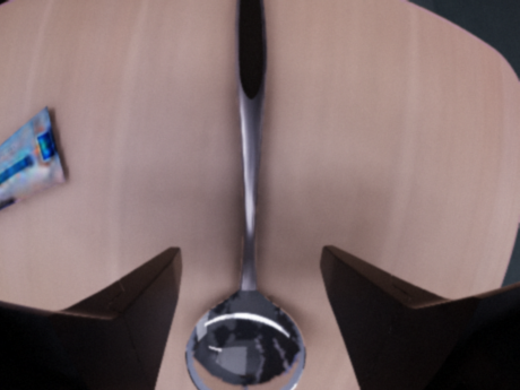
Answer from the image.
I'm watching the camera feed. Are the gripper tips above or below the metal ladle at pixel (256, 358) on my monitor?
above
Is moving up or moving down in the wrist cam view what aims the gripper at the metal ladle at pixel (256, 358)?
down
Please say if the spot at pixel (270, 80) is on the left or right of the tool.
right
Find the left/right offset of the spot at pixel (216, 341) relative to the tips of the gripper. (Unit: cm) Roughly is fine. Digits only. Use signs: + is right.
-2
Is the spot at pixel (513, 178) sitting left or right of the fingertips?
right
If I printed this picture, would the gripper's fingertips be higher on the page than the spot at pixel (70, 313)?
yes
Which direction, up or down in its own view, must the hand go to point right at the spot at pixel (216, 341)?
down
